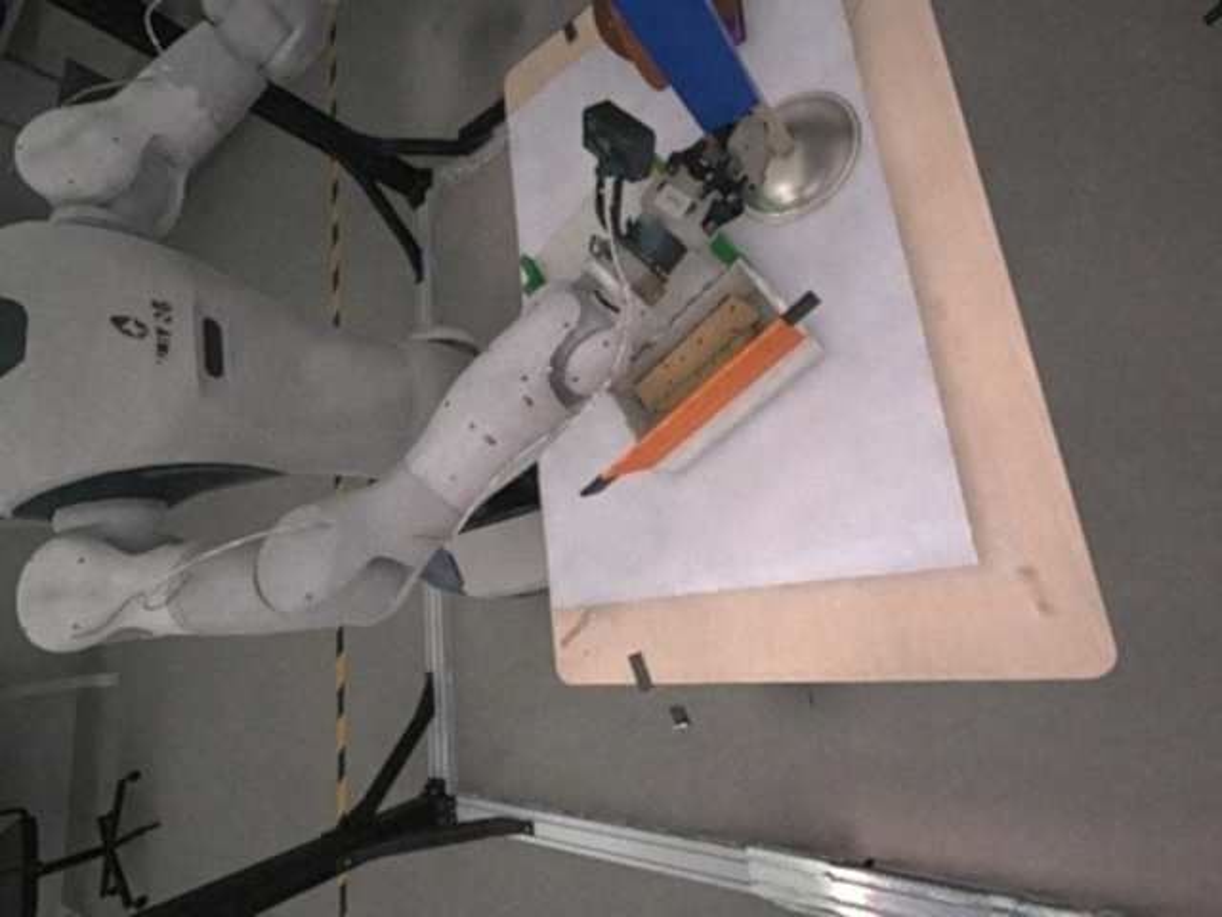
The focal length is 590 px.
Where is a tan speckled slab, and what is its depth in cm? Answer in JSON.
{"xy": [737, 316], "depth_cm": 65.0}
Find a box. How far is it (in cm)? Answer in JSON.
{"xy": [701, 421], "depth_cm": 59.7}
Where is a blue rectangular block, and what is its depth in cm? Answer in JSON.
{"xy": [684, 63], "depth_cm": 42.9}
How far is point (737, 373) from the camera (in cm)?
51.8
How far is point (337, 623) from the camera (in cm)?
54.6
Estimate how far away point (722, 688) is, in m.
1.317
